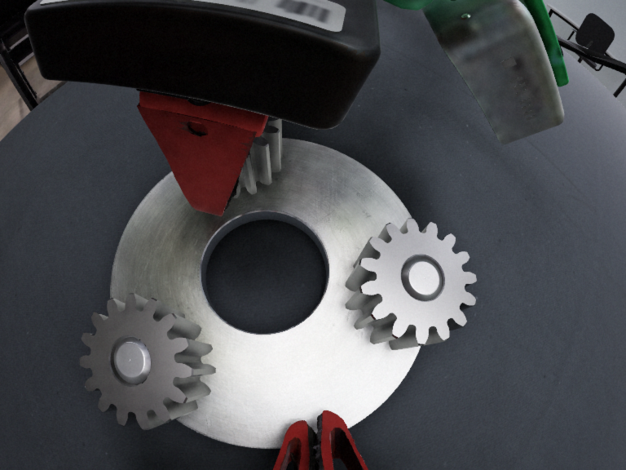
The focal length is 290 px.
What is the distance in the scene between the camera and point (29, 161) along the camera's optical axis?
0.135 metres

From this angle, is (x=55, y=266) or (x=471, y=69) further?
(x=55, y=266)

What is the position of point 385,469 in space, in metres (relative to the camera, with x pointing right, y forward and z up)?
(0.029, 0.083, -0.093)

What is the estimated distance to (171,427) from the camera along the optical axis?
0.085m

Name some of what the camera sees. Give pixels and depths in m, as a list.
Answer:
- metal planetary gear [152, 317]: 0.073 m

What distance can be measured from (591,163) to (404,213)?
24.7 cm

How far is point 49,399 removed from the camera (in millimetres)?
78

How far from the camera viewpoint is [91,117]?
0.502ft

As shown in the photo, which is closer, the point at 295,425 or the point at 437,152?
the point at 295,425

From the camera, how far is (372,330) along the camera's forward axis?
0.101 meters

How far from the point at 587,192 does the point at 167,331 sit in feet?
0.966

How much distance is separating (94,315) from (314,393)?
7.9 centimetres

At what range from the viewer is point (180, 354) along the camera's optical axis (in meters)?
0.073

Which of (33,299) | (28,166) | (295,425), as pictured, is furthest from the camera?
(28,166)

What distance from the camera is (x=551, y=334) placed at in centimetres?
10.9

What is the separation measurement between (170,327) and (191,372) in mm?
14

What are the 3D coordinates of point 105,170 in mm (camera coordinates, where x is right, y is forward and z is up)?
(-121, 133, 37)

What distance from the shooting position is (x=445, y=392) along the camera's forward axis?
98 mm
